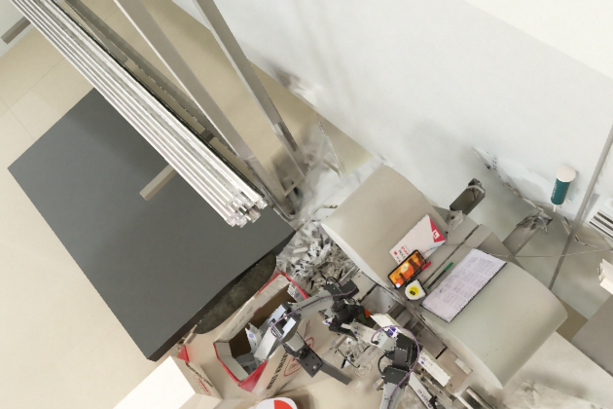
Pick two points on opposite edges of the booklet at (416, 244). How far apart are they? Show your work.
True span ≈ 21.1 cm
Endpoints: (398, 263), (436, 226)
Span in the image = √((436 - 398)² + (263 - 226)²) = 53 px
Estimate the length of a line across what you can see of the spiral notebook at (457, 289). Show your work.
True span ≈ 30.5 cm
Endpoints: (434, 314), (490, 255)
Span in the image = √((490 - 434)² + (314 - 255)²) = 81 px
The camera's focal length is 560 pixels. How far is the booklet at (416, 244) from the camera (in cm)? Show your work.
Depth = focal length × true span / span in the image = 560 × 21.1 / 53 = 222.9 cm
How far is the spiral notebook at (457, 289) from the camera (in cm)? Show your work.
Depth = focal length × true span / span in the image = 560 × 30.5 / 81 = 210.9 cm
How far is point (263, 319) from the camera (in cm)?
327.3
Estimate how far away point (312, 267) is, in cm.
346.7
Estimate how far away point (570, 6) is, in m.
1.364
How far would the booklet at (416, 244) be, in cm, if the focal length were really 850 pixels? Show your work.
Depth = focal length × true span / span in the image = 850 × 21.1 / 53 = 338.4 cm
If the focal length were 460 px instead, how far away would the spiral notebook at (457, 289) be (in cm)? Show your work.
Depth = focal length × true span / span in the image = 460 × 30.5 / 81 = 173.2 cm
